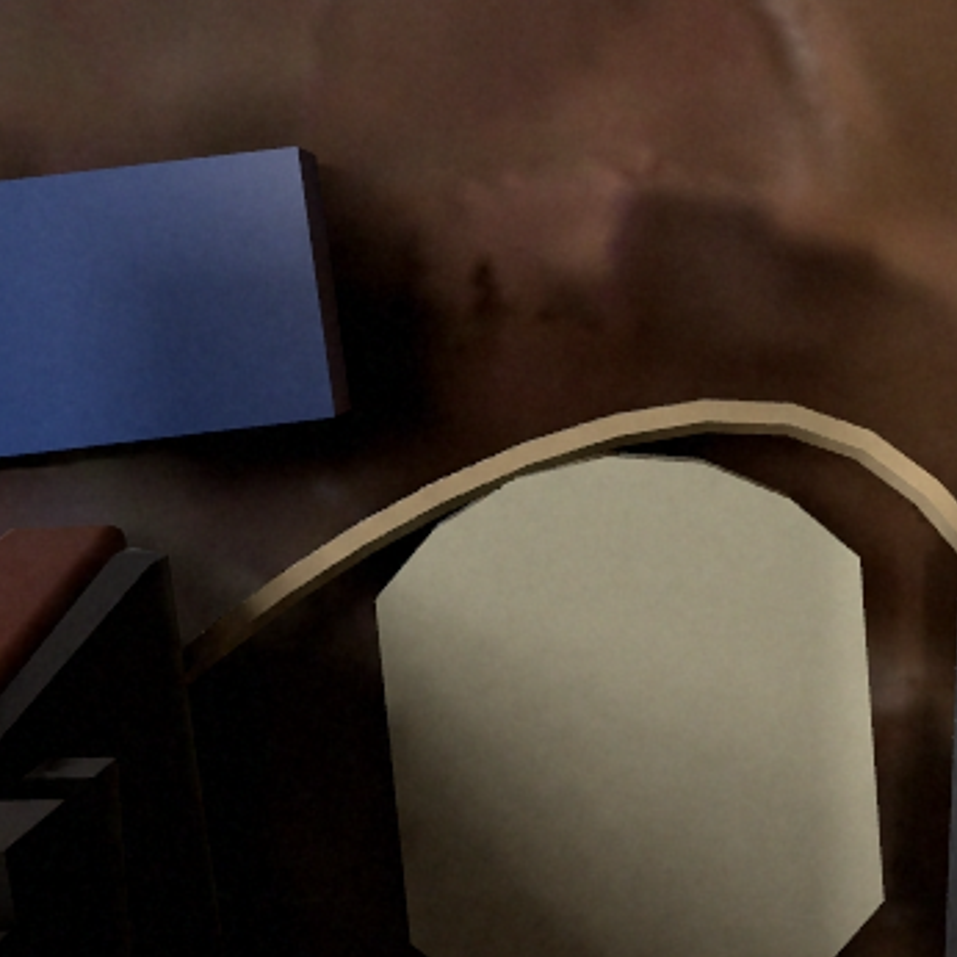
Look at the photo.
Prompt: How far must the end effector move forward until its tips are level with pixel [712, 153]? Tell me briefly.
Response: Something like 0.9cm.

Prompt: Horizontally speaking, is pixel [330, 283] right of the tool tip?
Response: No

Prompt: In the camera's picture, would you move the gripper up or down to point at pixel [330, 283]? Answer in a sentence.
Response: I'd say up.

Prompt: Move the end effector until it points at pixel [712, 153] — how far in each direction, sideways and vertical? Tell me briefly.
Response: 0.5cm right and 2.5cm up to line up with pixel [712, 153].

Prompt: Estimate the distance from the camera to pixel [330, 283]. Answer in a sentence.
Response: Its depth is about 6.4cm.

